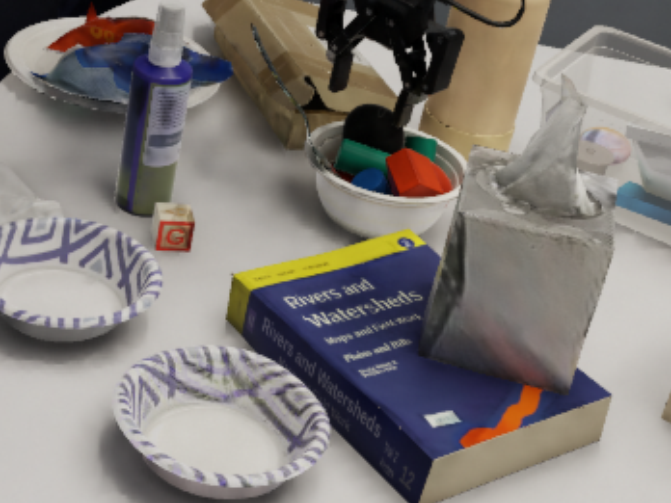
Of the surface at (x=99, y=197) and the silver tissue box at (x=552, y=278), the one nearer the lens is the silver tissue box at (x=552, y=278).
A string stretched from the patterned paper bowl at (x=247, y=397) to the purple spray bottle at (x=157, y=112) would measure 282 millimetres.
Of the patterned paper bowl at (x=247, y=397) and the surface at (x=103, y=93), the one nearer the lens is the patterned paper bowl at (x=247, y=397).
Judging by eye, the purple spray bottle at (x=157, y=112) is 1190 millimetres from the camera.
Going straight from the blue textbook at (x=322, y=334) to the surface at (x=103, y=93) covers 420 millimetres.
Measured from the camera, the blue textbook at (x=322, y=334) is 1068 millimetres away.
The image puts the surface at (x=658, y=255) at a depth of 1374 millimetres.
